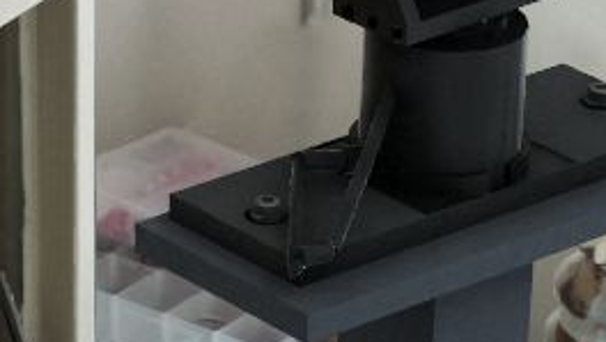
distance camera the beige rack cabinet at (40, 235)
about 2.03 meters

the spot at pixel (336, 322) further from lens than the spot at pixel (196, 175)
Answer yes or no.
no

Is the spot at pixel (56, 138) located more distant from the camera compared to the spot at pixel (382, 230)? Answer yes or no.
yes

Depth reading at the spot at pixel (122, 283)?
about 2.68 meters

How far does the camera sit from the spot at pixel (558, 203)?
about 1.73 meters

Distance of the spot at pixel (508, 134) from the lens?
about 1.71 meters

